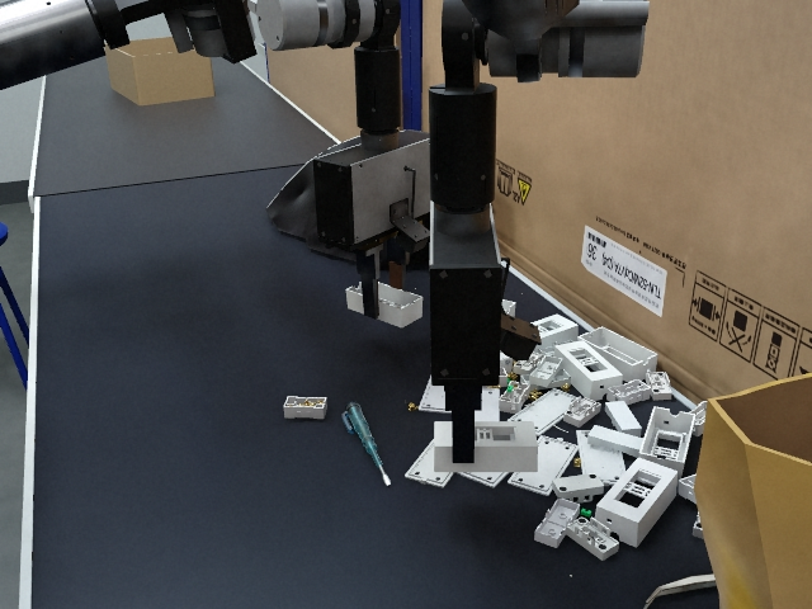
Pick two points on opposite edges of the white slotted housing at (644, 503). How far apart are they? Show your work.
Actual size ≈ 4.2 cm
Edges: (616, 481), (660, 515)
Apparent size = √((660 − 616)² + (515 − 481)²) = 56 px
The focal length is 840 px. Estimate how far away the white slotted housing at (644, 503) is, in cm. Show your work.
Depth = focal length × actual size / apparent size = 840 × 4.2 / 56 = 63.0 cm
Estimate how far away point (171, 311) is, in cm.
102.1
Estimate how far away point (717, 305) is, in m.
0.761
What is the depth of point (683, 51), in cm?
75.1
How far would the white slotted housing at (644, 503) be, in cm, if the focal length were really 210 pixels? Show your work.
Depth = focal length × actual size / apparent size = 210 × 4.2 / 56 = 15.8 cm
